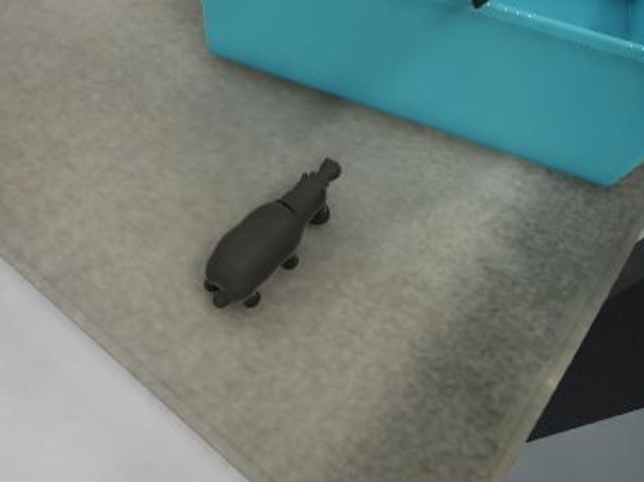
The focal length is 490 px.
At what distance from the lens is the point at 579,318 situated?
0.309 metres

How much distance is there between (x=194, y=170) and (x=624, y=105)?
0.825 feet

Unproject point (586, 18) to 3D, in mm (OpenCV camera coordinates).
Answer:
(214, -182, 463)

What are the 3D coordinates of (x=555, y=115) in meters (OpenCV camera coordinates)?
(0.137, -0.074, 0.330)

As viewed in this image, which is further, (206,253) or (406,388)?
(206,253)

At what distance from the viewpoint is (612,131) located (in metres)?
0.327

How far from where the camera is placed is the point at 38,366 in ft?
0.785

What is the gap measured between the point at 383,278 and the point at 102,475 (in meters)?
0.186

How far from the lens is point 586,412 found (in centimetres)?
77.4

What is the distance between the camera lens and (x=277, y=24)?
33.6cm

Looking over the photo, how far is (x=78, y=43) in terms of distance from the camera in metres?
0.363

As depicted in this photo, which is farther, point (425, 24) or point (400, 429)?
point (425, 24)

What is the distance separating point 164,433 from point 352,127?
0.238 metres

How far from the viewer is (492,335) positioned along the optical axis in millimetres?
293

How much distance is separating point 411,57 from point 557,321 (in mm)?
180

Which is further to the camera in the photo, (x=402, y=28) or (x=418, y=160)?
(x=418, y=160)

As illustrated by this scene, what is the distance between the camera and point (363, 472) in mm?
240
